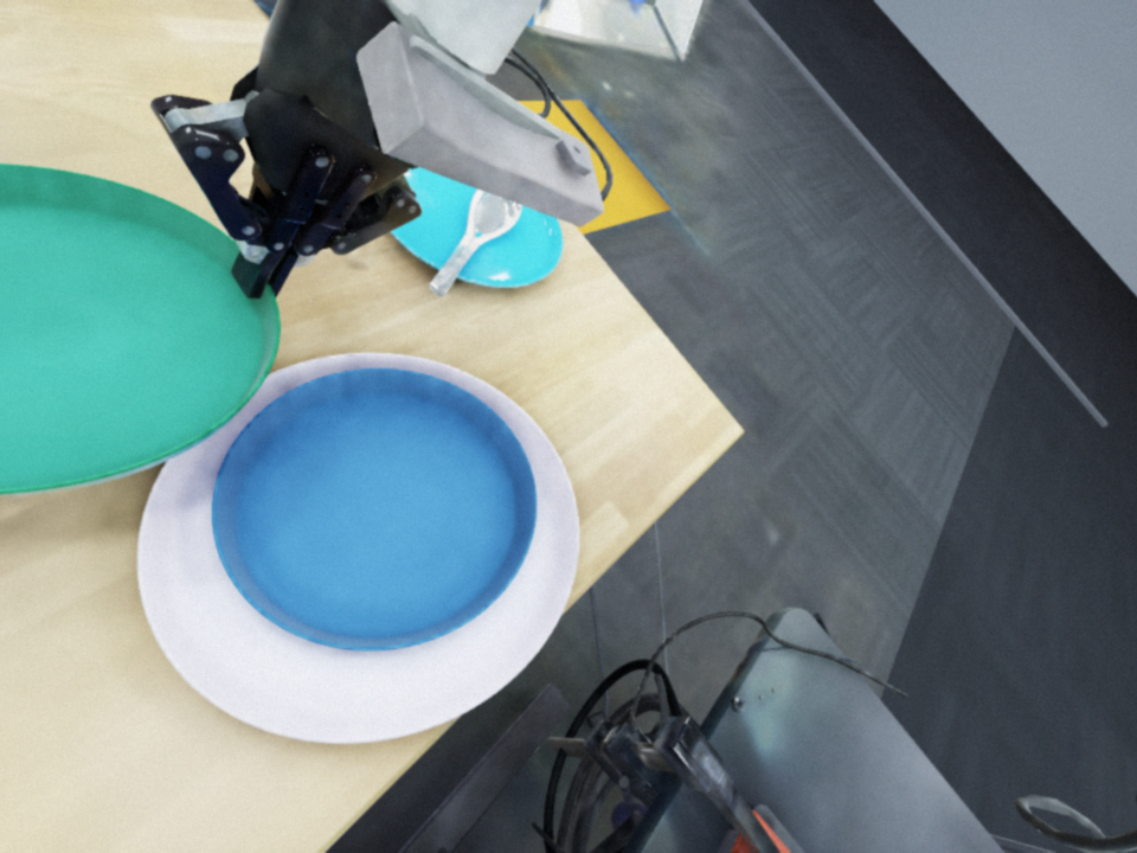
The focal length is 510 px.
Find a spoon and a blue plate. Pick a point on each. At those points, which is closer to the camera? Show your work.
Spoon: pixel (490, 220), depth ≈ 48.8 cm
Blue plate: pixel (316, 551), depth ≈ 30.5 cm
Comparison: 30.5 < 48.8
Closer: blue plate
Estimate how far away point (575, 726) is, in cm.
45.6
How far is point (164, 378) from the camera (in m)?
0.262
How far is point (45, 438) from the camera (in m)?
0.229
